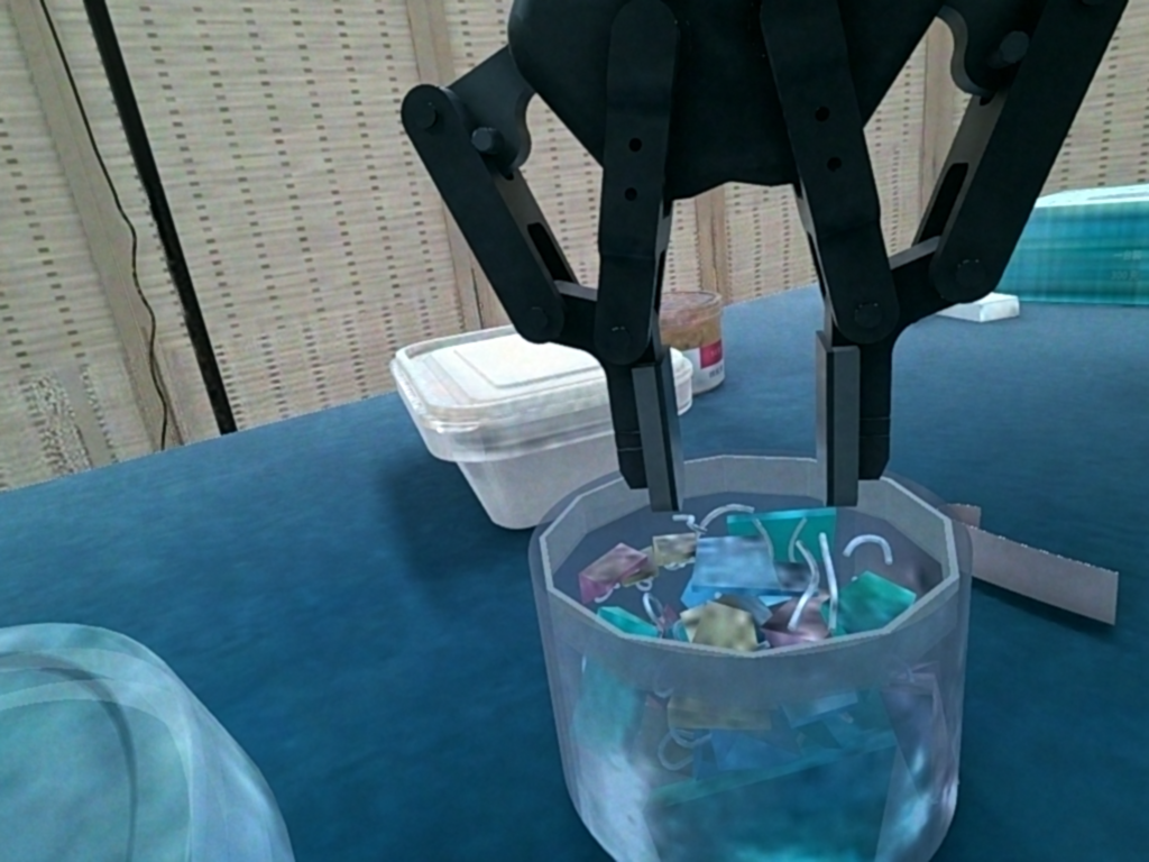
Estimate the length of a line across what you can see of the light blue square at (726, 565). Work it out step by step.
Physical size ≈ 1.9 cm
Edge pixels: (693, 567), (772, 564)
Size in pixels = √((772 - 693)² + (567 - 564)²) = 79 px
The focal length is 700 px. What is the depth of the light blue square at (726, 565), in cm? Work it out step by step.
Distance from the camera = focal length · physical size / size in pixels = 700 · 1.9 / 79 = 16.8 cm
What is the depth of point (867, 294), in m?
0.139
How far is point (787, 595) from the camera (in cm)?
18.0
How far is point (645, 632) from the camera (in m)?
0.156
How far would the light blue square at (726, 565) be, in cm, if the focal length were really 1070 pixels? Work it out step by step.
Distance from the camera = focal length · physical size / size in pixels = 1070 · 1.9 / 79 = 25.7 cm
